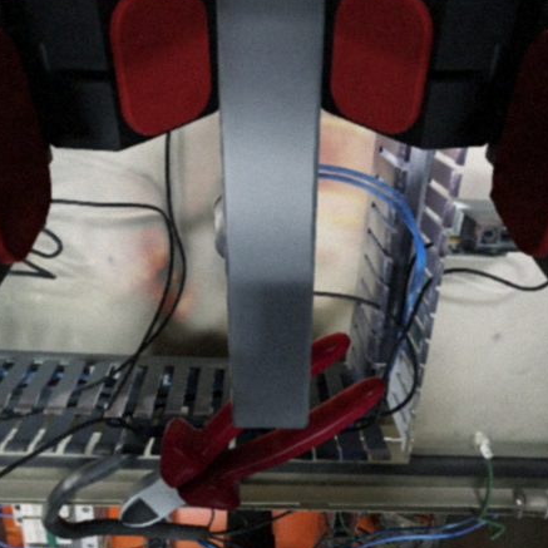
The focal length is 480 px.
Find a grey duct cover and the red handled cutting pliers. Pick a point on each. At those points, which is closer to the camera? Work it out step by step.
Grey duct cover: pixel (291, 8), depth ≈ 13.4 cm
Red handled cutting pliers: pixel (187, 449), depth ≈ 23.4 cm
Depths: 13.4 < 23.4
Answer: grey duct cover
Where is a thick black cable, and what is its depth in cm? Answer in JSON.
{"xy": [62, 524], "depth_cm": 31.4}
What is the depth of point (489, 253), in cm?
25.7
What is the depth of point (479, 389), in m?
0.310
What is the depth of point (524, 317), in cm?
29.5
